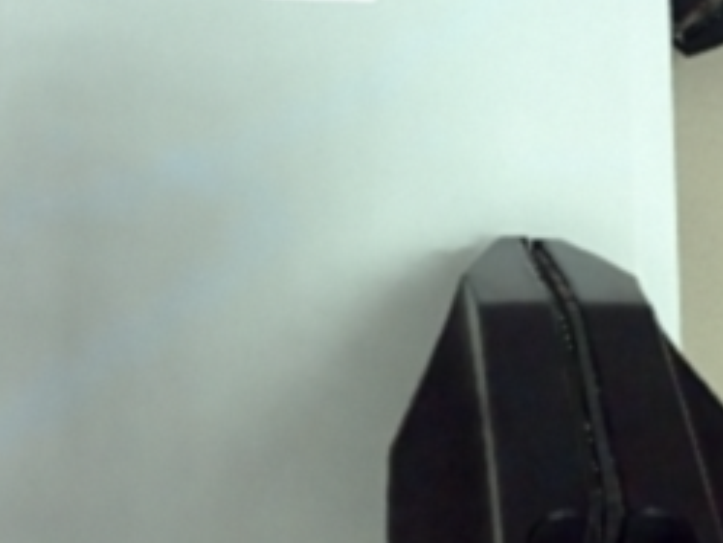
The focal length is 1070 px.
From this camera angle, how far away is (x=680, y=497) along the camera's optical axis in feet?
0.256

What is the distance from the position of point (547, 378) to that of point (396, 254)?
4.4 centimetres

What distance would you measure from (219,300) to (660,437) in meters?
0.063

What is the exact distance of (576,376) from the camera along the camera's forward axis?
0.310 ft

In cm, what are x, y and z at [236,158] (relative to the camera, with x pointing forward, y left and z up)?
(13.3, 1.5, 1.4)

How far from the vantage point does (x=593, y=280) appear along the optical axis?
0.346 ft

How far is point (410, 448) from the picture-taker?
92mm

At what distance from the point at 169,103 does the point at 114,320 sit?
0.089 feet

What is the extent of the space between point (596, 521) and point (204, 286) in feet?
0.213

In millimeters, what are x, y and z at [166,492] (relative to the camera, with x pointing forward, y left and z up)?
(127, 22, -25)

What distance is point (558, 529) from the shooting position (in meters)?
0.078

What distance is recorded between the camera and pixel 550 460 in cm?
8.1

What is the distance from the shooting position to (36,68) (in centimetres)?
13.5

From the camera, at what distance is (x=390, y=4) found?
135 millimetres

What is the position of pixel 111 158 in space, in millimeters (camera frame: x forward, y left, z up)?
(133, 29, 13)

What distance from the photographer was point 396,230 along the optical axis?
0.131 meters
